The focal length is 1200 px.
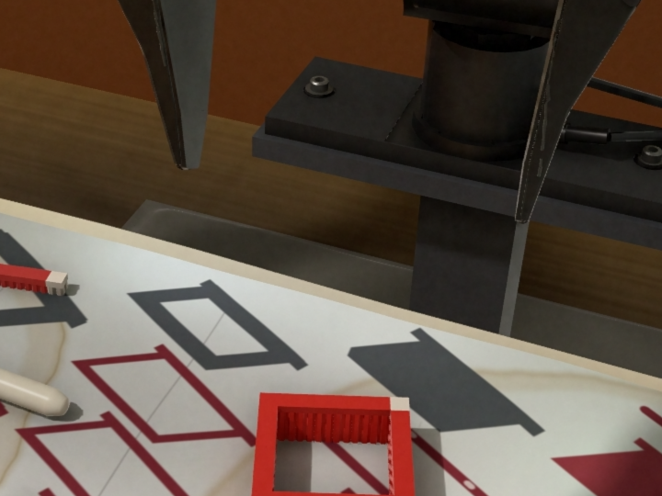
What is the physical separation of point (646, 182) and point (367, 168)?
13.7 cm

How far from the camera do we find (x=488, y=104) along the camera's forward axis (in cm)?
57.7

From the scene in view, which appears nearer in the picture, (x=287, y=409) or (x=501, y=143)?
(x=287, y=409)

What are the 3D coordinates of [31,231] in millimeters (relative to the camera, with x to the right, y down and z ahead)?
(-137, -8, 553)

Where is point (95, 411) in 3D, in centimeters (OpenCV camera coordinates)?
(-9.0, 6.3, 46.0)

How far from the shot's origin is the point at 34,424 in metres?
0.453

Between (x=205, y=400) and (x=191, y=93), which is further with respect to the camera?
(x=205, y=400)

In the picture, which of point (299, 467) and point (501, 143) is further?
point (501, 143)

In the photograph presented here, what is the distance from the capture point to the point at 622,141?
2.006 feet

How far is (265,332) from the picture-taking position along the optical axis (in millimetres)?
501

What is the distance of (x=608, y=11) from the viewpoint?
0.788 feet

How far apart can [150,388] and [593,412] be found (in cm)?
17.4

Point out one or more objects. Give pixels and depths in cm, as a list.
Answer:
- red brick bar (46, 286): 51.4 cm
- red square brick ring (331, 414): 44.3 cm

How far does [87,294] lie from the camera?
20.37 inches

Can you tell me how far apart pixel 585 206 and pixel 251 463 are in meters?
0.229

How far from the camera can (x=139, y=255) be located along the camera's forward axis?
1.776ft

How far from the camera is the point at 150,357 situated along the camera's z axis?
0.486 metres

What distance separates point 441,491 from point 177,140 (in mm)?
196
